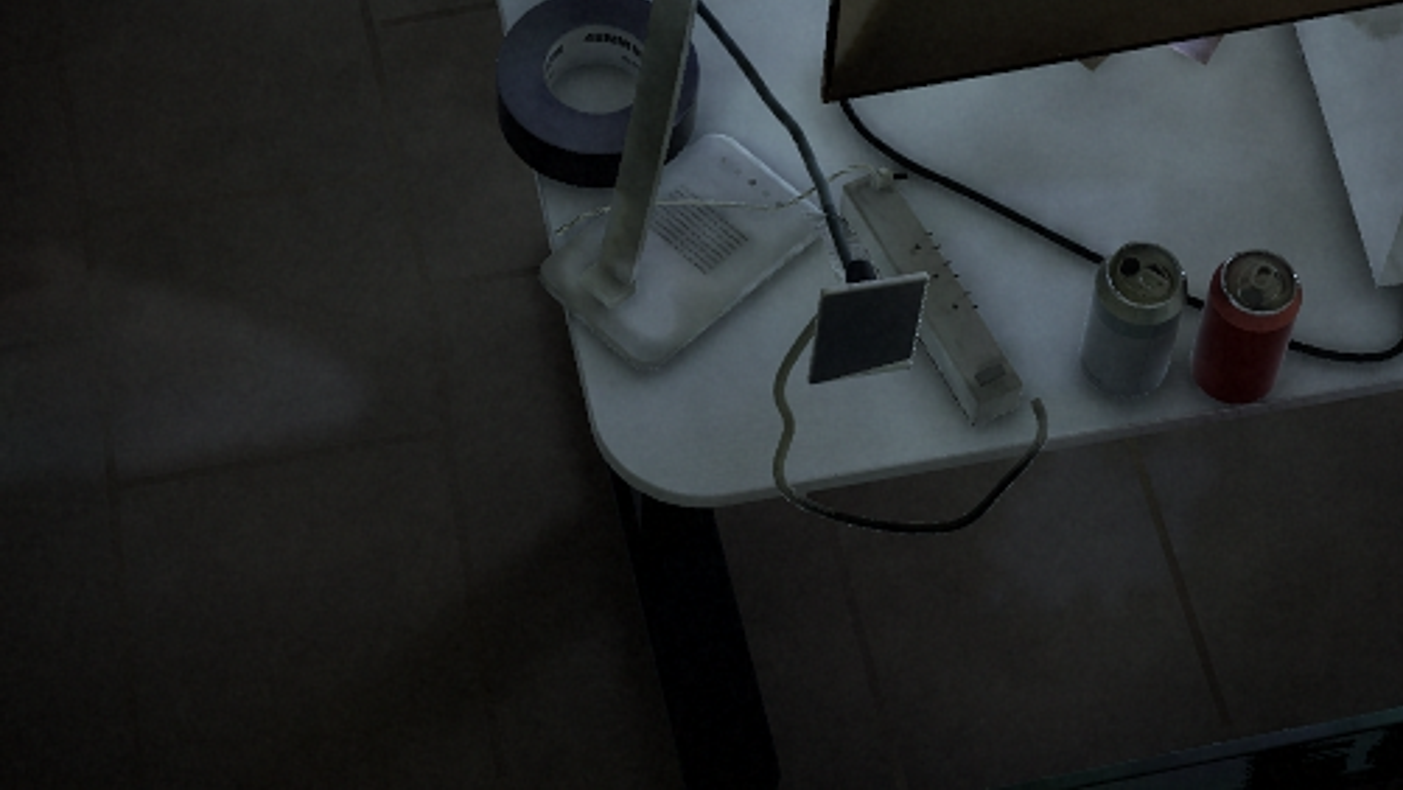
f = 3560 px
Edge to edge, how wide is the red soda can at x=1225, y=345? Use a full sentence.
The physical width of the red soda can at x=1225, y=345 comes out to 0.07 metres.
What does the silver soda can at x=1132, y=331 measure across? Use a full sentence.
A gripper closing on the silver soda can at x=1132, y=331 needs an opening of about 0.06 metres.
